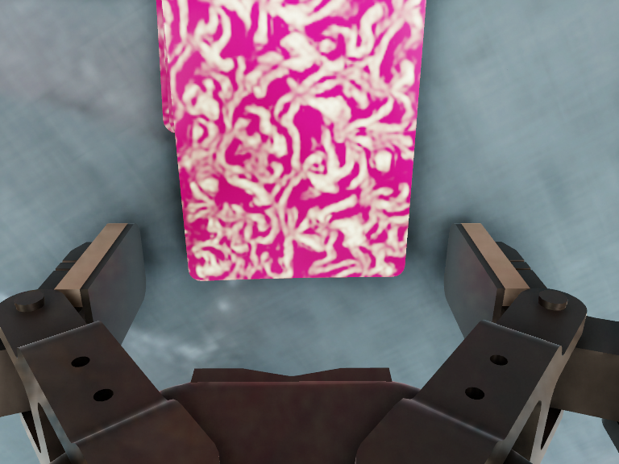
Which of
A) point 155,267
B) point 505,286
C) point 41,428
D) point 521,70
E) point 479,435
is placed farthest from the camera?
point 155,267

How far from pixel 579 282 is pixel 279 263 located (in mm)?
84

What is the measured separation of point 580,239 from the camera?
153 millimetres

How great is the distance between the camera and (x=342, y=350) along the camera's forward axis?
0.549 ft

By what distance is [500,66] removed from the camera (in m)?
0.134

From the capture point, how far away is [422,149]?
0.142 metres

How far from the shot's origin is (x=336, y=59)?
5.04 inches

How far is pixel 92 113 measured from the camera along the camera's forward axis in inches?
5.41

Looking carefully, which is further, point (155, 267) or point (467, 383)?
point (155, 267)

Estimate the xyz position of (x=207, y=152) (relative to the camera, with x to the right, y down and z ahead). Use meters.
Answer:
(-0.024, -0.019, 0.136)

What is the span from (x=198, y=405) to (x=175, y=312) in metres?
0.084

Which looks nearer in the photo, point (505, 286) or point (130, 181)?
point (505, 286)

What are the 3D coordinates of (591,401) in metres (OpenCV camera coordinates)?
(0.052, 0.031, 0.104)

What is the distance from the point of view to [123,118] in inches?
5.44

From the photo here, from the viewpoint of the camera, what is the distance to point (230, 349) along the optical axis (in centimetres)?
16.7

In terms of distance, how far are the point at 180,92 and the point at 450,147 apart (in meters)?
0.067

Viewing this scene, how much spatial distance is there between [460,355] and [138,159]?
96 mm
